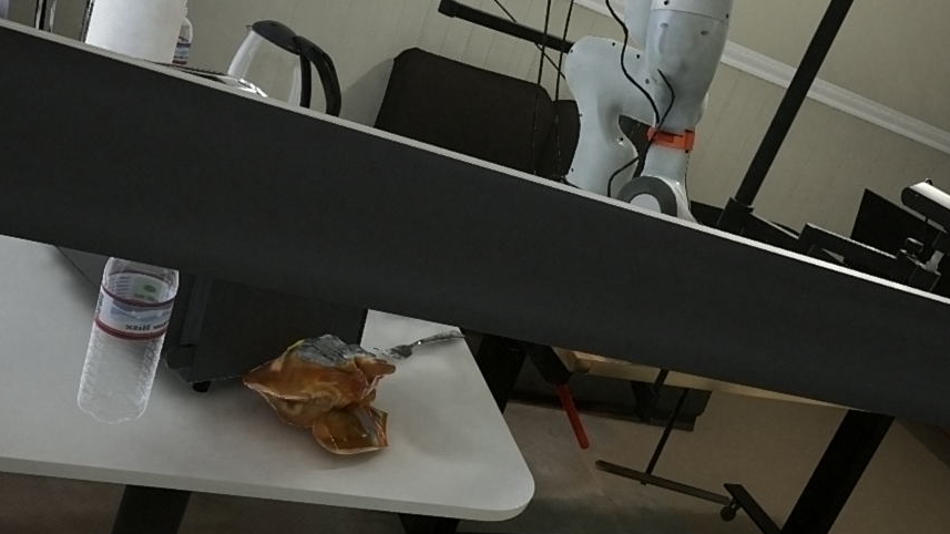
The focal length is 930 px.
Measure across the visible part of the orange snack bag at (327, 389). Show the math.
Physical size ~ 14.5 cm
Edge pixels: (273, 359), (386, 421)
Size in pixels = sqrt((386 - 273)**2 + (421 - 359)**2) = 129 px
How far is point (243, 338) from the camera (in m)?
0.97
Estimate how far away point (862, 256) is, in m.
1.38
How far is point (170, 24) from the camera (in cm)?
153.6
